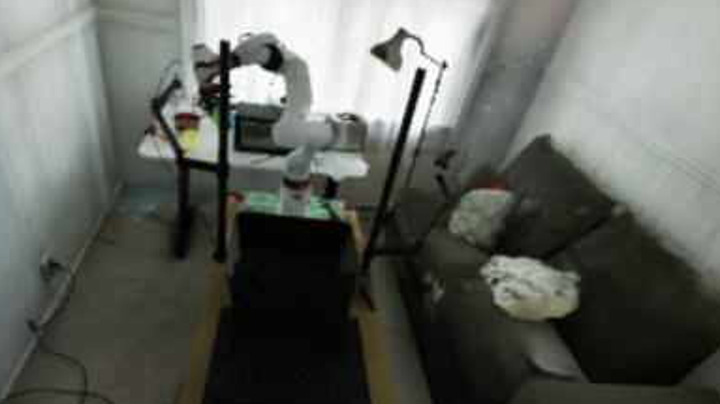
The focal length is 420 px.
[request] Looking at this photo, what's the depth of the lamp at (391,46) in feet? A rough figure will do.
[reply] 7
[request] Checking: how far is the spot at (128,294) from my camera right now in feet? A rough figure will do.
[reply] 7
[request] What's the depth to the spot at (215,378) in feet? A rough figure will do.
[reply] 3
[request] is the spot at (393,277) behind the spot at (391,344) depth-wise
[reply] Yes
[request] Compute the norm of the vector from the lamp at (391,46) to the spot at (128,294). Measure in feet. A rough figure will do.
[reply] 6
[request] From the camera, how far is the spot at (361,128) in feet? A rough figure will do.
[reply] 8
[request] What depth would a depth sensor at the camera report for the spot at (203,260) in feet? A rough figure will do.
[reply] 8
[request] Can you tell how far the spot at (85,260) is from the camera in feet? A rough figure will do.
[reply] 8
